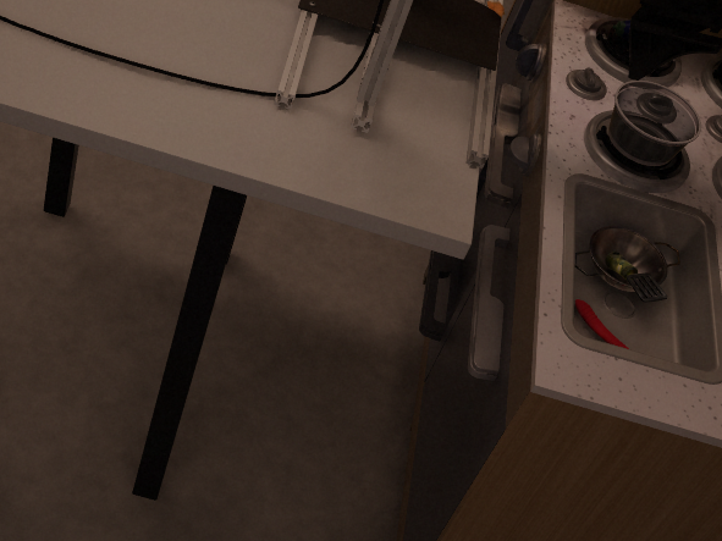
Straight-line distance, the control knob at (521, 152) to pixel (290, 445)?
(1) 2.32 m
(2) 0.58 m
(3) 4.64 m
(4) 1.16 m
(2)
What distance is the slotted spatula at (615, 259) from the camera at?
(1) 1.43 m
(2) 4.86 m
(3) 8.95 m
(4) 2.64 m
(1)
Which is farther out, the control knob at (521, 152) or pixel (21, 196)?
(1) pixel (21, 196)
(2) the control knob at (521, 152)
(1)
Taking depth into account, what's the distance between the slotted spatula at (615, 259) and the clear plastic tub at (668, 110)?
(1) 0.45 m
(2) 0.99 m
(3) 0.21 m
(3)
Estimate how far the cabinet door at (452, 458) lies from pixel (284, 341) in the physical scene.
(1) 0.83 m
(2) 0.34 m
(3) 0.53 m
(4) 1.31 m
(3)
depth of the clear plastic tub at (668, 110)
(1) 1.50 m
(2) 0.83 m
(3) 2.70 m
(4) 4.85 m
(1)
